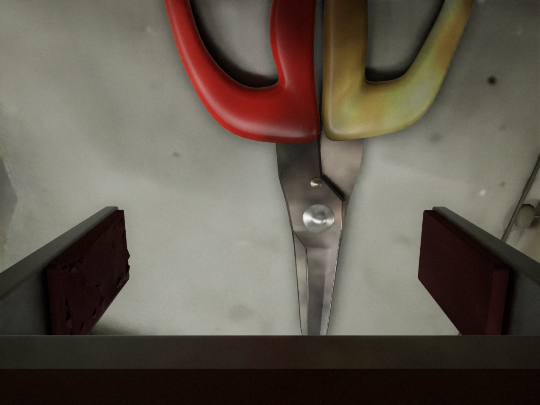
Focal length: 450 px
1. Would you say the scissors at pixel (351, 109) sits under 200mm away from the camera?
yes
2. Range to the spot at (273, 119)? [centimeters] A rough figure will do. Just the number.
14
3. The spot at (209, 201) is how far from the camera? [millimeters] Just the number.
164
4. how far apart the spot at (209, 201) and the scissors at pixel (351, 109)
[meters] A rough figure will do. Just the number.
0.06
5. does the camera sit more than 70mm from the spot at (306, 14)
yes
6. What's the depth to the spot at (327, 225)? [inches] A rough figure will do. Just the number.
6
